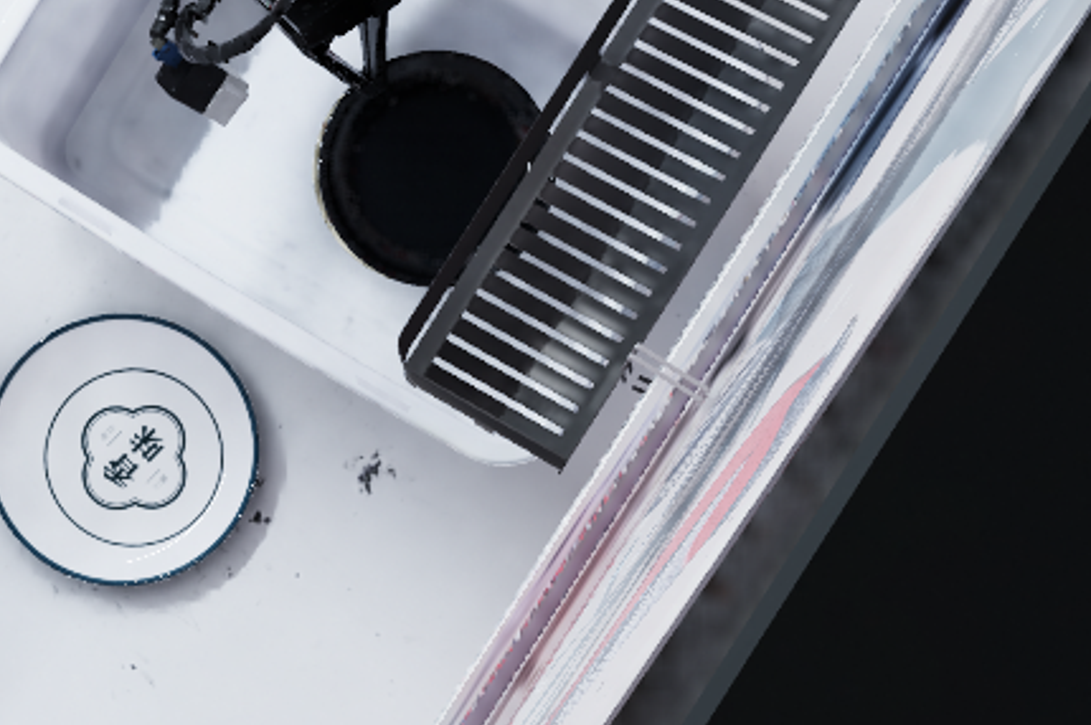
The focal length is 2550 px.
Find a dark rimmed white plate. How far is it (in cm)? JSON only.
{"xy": [140, 419], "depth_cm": 167.8}
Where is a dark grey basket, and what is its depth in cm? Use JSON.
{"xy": [592, 54], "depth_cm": 134.4}
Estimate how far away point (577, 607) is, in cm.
126.3
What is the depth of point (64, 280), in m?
1.69
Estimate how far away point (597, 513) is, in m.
1.27
